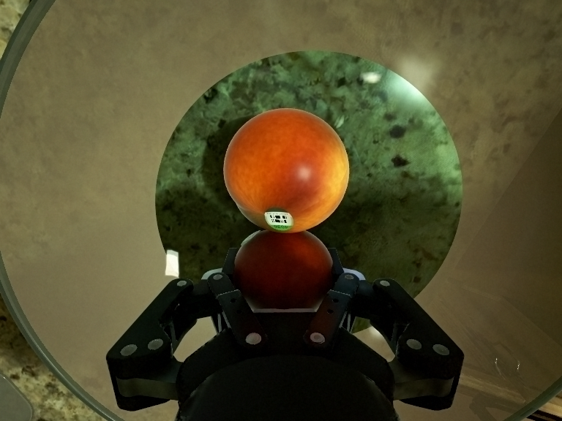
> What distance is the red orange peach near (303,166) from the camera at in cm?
14.3 cm.
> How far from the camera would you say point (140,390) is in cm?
11.6 cm.
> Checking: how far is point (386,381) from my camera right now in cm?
10.6 cm.
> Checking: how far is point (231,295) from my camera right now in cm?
14.4 cm.
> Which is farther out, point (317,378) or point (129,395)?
Point (129,395).
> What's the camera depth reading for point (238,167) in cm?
15.1 cm.
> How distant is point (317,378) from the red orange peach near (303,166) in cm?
9.3 cm.
